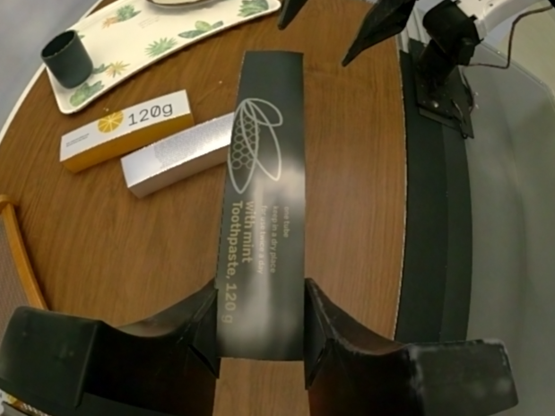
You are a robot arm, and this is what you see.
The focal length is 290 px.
the silver toothpaste box near (159,162) sideways distance from gripper:
left: 132 millimetres
fingertips to the silver toothpaste box near (159,162) along approach axis:
175 millimetres
